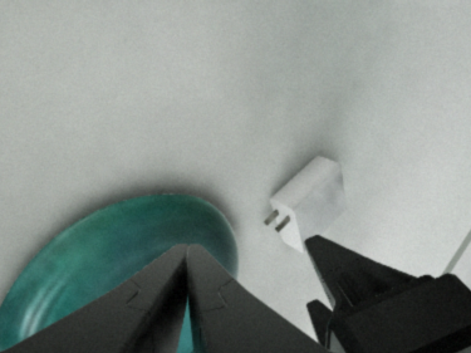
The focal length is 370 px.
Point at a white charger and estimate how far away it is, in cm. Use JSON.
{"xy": [318, 189], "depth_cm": 30.2}
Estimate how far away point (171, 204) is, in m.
0.229
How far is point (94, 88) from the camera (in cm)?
18.7
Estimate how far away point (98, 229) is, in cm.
20.4
